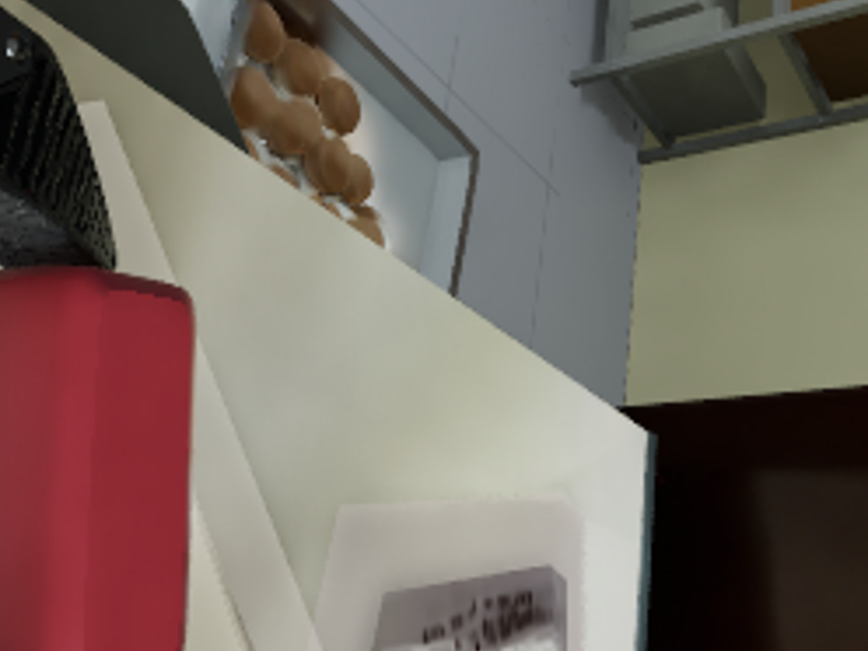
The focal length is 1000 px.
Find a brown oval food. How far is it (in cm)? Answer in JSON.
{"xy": [246, 106], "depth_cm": 144.3}
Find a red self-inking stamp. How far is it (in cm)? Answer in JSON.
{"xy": [54, 523], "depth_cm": 14.6}
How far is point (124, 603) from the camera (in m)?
0.151
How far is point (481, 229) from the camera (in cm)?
206.3
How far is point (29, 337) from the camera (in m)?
0.154
